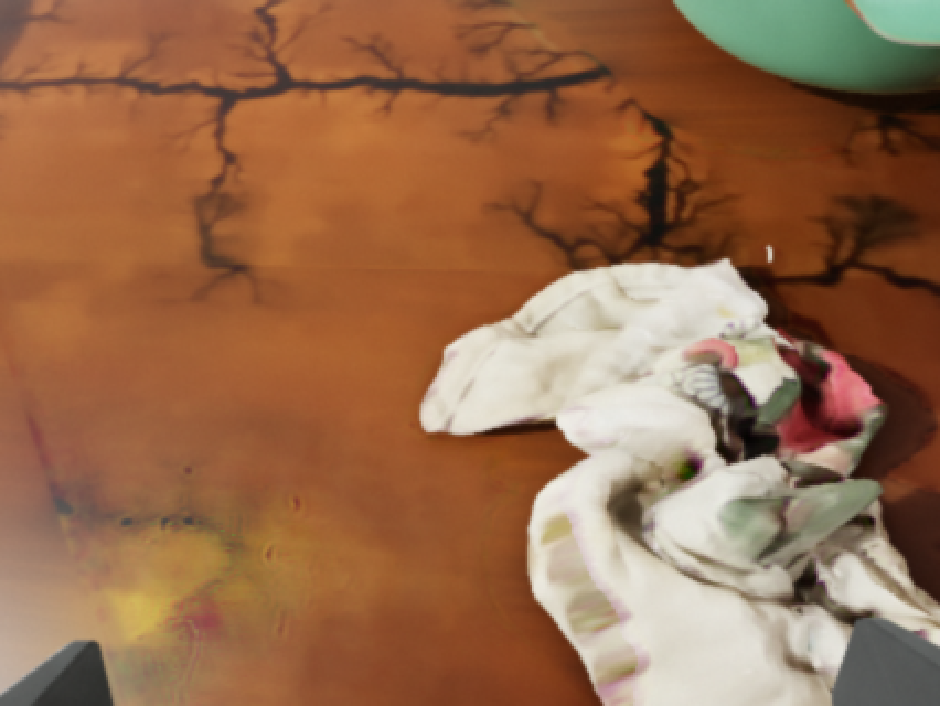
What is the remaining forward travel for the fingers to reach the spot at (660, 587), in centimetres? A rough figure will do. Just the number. 14
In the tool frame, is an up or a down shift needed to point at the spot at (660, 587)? down
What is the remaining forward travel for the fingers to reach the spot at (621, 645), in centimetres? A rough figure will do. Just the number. 14
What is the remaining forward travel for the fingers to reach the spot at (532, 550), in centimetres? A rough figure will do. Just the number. 18
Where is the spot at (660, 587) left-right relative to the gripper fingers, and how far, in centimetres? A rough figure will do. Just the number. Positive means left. -8
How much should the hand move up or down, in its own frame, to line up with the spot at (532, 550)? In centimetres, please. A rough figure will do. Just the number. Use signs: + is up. -13
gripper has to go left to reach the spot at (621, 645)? No
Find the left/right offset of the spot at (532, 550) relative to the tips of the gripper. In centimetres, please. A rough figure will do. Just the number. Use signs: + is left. -5
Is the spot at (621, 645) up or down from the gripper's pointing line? down
